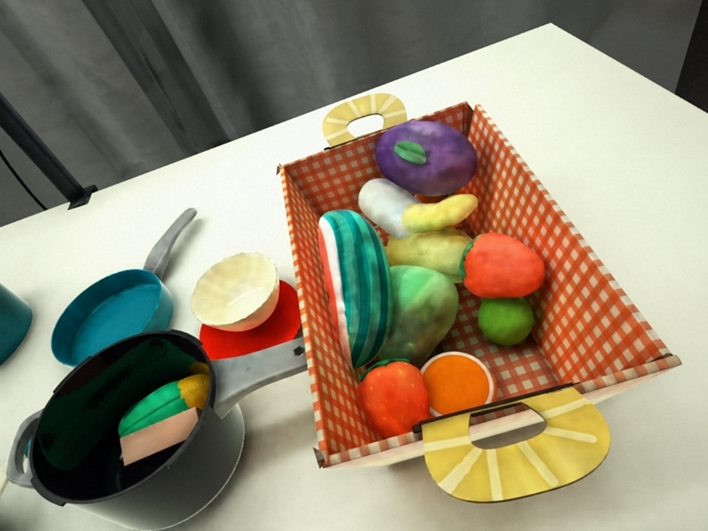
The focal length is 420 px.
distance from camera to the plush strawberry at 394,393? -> 10 inches
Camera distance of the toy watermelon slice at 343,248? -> 12 inches
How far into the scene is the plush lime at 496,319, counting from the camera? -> 11 inches
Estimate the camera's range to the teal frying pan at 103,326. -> 17 inches
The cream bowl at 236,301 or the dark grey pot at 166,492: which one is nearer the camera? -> the dark grey pot
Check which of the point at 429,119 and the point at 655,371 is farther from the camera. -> the point at 429,119
